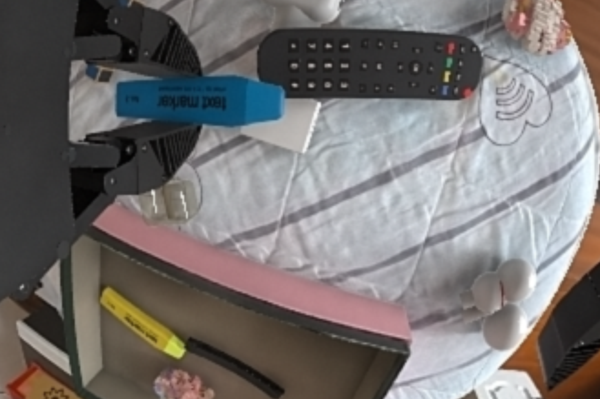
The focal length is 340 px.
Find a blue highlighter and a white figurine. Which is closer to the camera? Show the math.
Blue highlighter: pixel (181, 104), depth: about 16.7 cm
White figurine: pixel (493, 292), depth: about 22.1 cm
Comparison: 16.7 < 22.1
Closer to the camera: blue highlighter
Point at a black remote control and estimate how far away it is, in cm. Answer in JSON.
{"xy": [456, 61], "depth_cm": 20.7}
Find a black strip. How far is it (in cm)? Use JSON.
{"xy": [206, 354], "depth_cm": 27.2}
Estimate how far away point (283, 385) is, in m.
0.281
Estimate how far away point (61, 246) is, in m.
0.067
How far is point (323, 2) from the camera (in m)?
0.199
